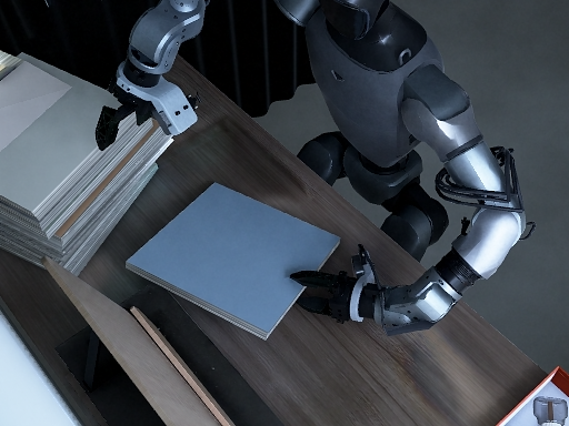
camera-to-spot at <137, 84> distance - 90.7 cm
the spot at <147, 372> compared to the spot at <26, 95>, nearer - the spot at <147, 372>
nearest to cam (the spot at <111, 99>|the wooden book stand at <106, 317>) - the wooden book stand at <106, 317>
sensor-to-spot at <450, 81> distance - 96.6 cm
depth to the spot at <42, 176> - 101.5 cm
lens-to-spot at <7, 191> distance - 100.0 cm
